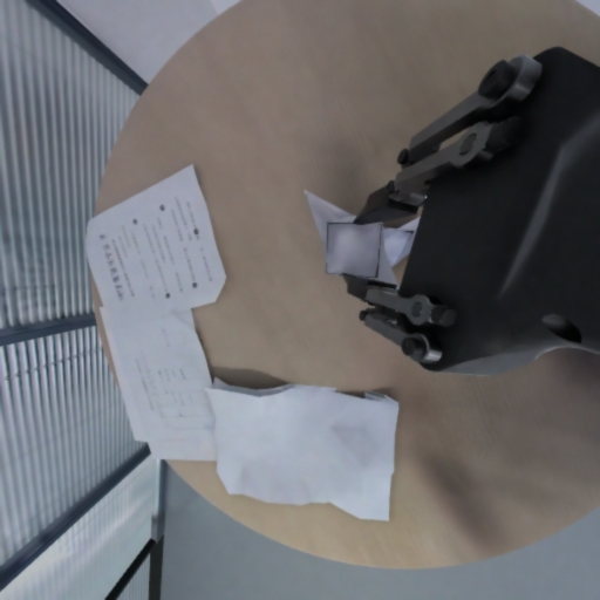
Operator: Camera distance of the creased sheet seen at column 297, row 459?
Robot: ~32.1 centimetres.
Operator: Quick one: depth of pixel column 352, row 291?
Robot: ~13.8 centimetres.
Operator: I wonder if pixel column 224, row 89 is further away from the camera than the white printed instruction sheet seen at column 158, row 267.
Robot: No.
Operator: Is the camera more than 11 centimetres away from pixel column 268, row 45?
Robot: Yes.
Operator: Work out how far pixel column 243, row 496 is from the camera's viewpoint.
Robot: ~36.7 centimetres.
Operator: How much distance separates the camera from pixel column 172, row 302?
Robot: ~33.5 centimetres.
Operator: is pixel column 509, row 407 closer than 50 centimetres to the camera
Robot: Yes.
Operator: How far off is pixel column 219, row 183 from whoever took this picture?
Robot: ~28.5 centimetres.
